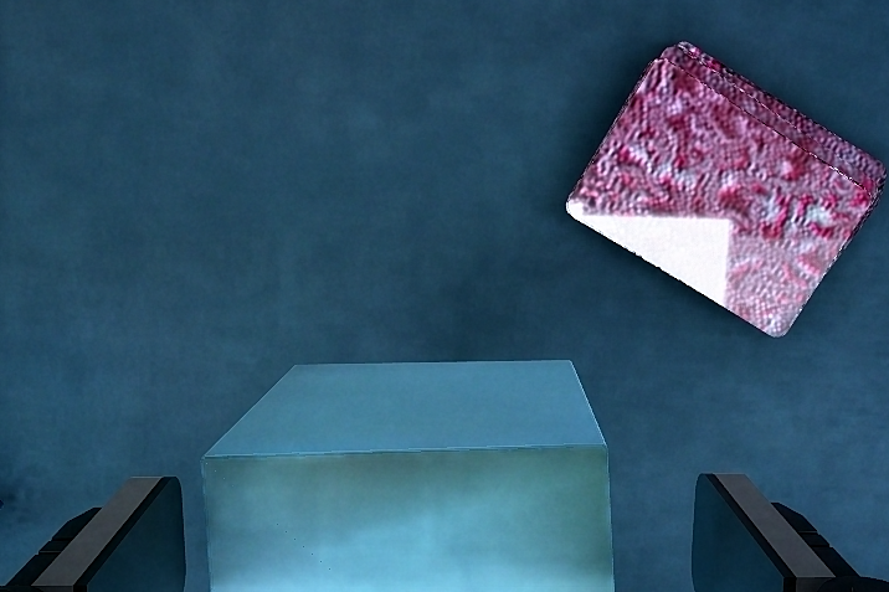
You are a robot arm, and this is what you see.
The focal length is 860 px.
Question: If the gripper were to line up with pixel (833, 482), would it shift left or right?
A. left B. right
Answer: B. right

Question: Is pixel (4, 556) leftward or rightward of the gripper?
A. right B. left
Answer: B. left

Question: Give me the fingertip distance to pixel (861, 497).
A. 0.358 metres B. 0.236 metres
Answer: B. 0.236 metres

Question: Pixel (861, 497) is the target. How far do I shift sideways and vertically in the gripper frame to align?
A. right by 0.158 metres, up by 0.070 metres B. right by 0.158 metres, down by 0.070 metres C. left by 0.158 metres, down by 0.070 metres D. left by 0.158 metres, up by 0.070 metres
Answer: B. right by 0.158 metres, down by 0.070 metres

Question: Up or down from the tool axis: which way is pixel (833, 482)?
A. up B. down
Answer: B. down

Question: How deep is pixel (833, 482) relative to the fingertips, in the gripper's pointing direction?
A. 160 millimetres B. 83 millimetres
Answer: A. 160 millimetres

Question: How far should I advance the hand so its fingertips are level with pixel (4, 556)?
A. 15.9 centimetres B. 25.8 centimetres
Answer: A. 15.9 centimetres

